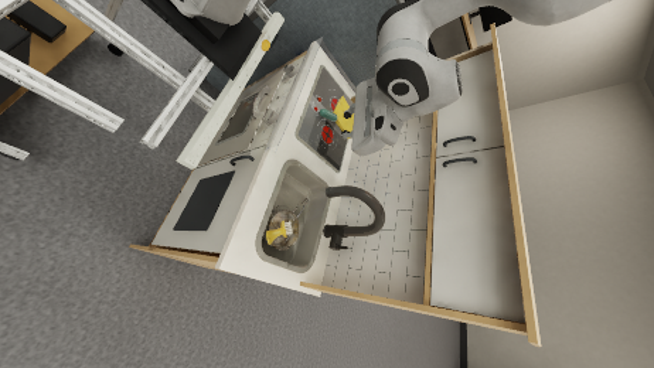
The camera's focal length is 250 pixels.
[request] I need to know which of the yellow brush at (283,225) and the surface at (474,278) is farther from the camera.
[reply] the yellow brush at (283,225)
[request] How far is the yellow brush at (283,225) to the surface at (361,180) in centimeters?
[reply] 26.3 cm
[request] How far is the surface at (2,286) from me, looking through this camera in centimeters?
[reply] 67.7 cm
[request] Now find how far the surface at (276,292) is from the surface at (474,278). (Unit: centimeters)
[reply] 111.3 cm
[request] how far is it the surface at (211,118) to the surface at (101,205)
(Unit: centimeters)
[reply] 65.6 cm
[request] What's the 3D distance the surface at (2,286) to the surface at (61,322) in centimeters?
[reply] 16.5 cm
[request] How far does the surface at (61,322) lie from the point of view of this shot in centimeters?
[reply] 74.6 cm
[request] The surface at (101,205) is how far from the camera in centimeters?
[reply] 82.8 cm
